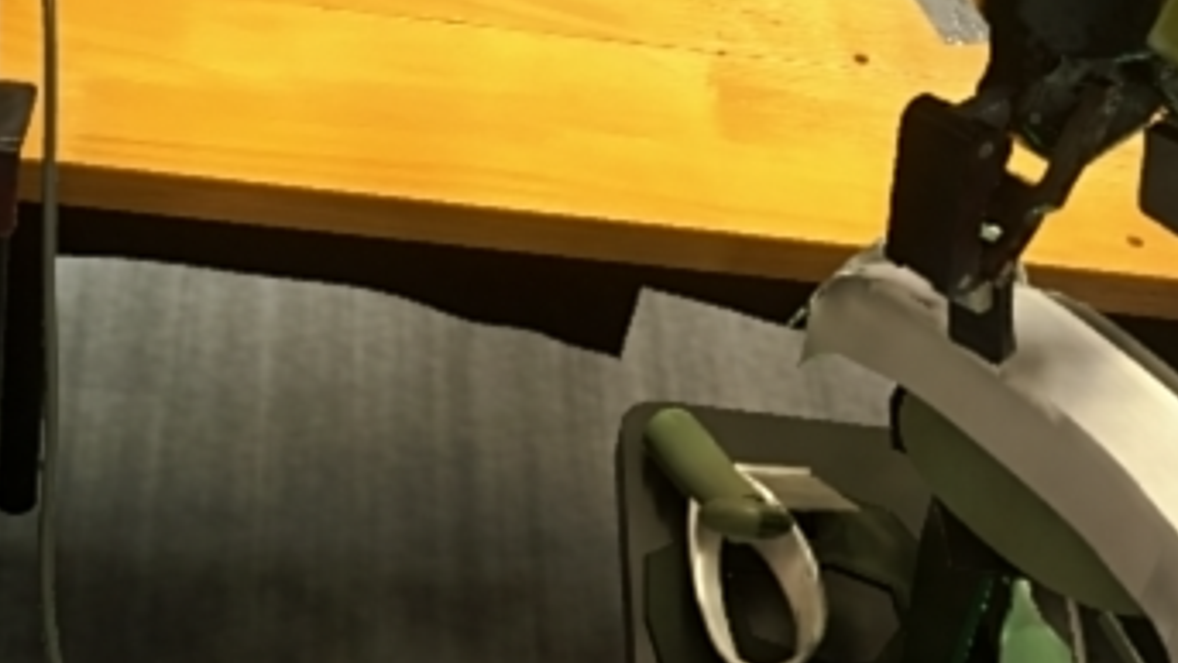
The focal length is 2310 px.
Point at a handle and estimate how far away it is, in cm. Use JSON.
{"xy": [767, 523], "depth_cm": 94.3}
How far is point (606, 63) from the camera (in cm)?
119.9
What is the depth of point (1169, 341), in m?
2.322
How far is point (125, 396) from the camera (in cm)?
216.8
